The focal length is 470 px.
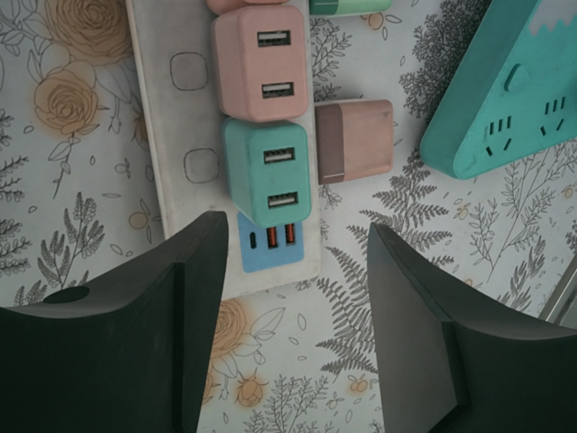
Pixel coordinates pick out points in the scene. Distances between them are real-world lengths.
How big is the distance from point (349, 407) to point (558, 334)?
0.30 metres

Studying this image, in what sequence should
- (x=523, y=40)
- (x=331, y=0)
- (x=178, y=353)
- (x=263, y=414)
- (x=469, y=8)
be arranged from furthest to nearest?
(x=263, y=414)
(x=469, y=8)
(x=523, y=40)
(x=331, y=0)
(x=178, y=353)

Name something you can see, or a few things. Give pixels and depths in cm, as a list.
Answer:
- pink plug (246, 67): 16.8 cm
- teal plug (271, 171): 18.2 cm

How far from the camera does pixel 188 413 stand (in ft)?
0.36

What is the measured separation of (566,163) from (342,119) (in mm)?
209

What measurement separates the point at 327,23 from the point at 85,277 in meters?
0.18

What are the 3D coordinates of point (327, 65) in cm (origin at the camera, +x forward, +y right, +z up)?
(25.9, 2.1, 8.3)

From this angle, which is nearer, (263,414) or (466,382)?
(466,382)

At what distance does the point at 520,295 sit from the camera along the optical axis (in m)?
0.37

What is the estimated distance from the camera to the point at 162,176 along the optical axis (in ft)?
0.71

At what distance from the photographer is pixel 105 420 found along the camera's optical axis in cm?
6.9

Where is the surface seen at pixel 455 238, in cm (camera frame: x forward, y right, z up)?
(32.8, 11.6, -1.6)

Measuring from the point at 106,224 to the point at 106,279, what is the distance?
6.43 inches

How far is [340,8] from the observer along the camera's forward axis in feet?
0.74

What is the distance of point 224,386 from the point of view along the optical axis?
0.957 feet

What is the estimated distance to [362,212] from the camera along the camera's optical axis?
0.965 feet

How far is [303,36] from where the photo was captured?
0.17m

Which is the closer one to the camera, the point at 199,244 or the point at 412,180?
the point at 199,244
